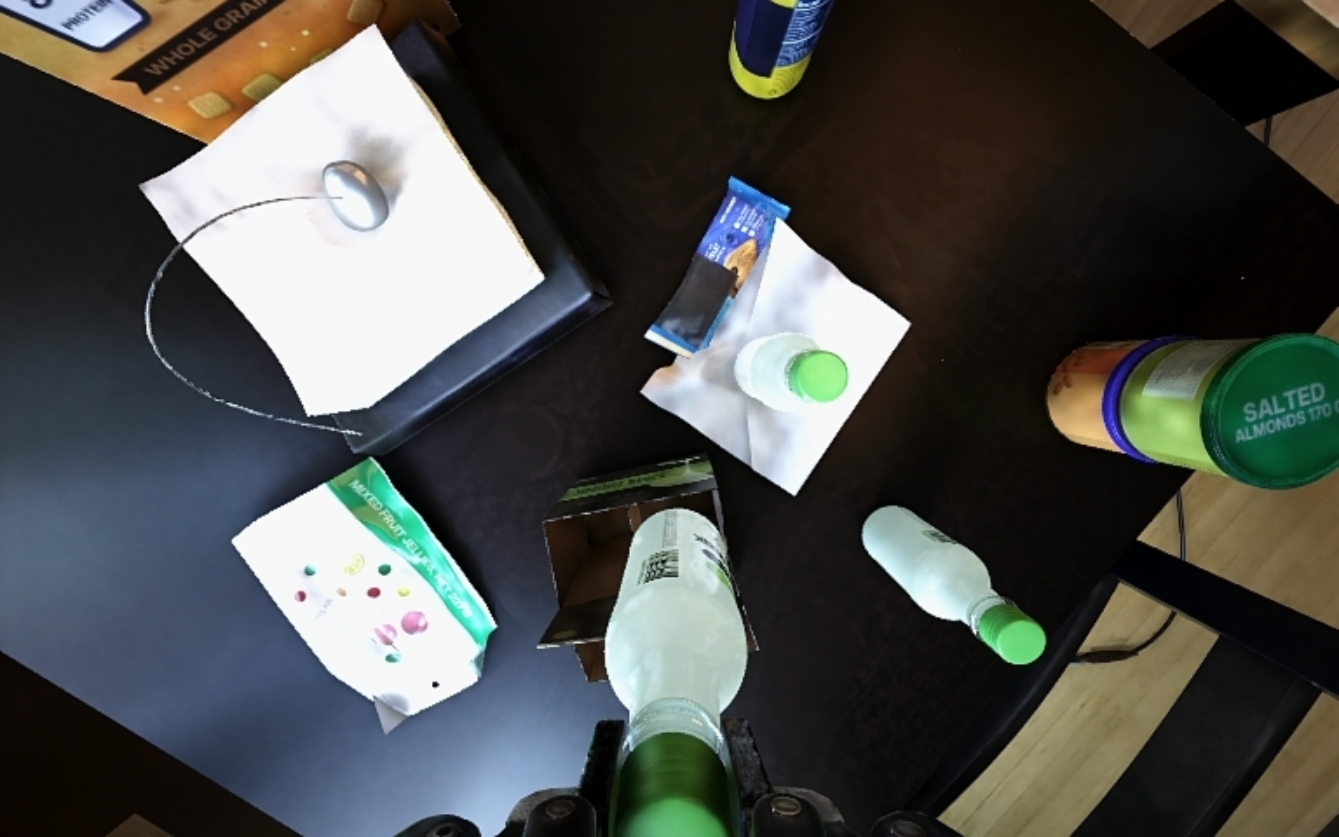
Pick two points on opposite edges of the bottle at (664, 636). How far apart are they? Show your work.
True size ≈ 4.6 cm
Edge pixels: (606, 636), (745, 636)
Size in pixels = 745 − 606 = 139 px
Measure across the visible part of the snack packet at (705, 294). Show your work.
True size ≈ 13.7 cm
Edge pixels: (674, 353), (761, 191)
Size in pixels = √((761 − 674)² + (353 − 191)²) = 184 px
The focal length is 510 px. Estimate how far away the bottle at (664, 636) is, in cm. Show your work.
Depth = focal length × true size / size in pixels = 510 × 4.6 / 139 = 16.9 cm
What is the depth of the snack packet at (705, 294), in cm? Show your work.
Depth = focal length × true size / size in pixels = 510 × 13.7 / 184 = 38.0 cm
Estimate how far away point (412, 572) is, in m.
0.421
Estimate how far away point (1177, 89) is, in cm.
38.0
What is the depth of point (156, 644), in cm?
44.5
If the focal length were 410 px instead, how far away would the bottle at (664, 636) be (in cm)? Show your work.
Depth = focal length × true size / size in pixels = 410 × 4.6 / 139 = 13.6 cm
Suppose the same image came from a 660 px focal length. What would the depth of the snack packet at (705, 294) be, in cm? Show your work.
Depth = focal length × true size / size in pixels = 660 × 13.7 / 184 = 49.1 cm
